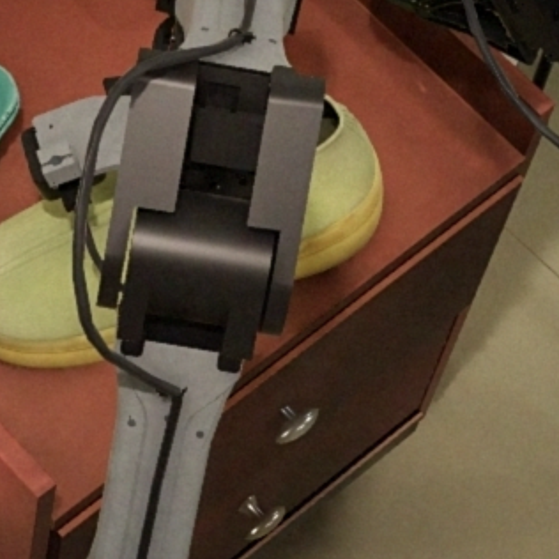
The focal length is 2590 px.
the point at (501, 306) camera distance = 2.16 metres
depth at the point at (386, 211) = 1.70 metres
the point at (213, 50) distance from lens = 1.23 metres
the point at (25, 236) distance from viewpoint = 1.59 metres
the point at (513, 75) observed depth = 1.71 metres
the point at (513, 75) → the point at (501, 306) length = 0.48 metres
camera range to the point at (528, 473) = 2.08 metres
